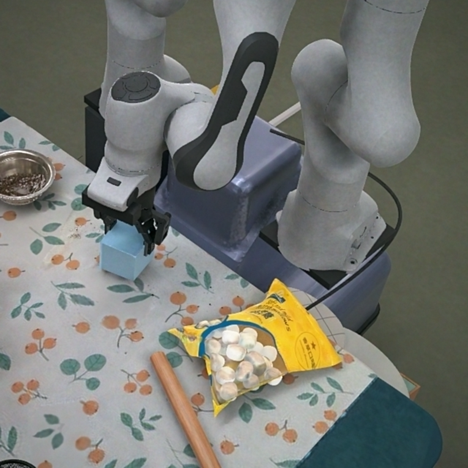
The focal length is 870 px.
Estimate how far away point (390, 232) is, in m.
1.64
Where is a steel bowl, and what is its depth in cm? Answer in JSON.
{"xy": [12, 160], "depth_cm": 163.0}
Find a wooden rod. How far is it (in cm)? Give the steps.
Location: (194, 432)
Opposite edges: (176, 415), (192, 408)
Size in the image = √((192 - 176)² + (415 - 408)²) = 17 px
Actual size ≈ 2.7 cm
Depth = focal length · actual size / size in the image = 870 · 2.7 / 17 = 138.2 cm
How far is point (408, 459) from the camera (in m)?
1.34
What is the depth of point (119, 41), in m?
1.64
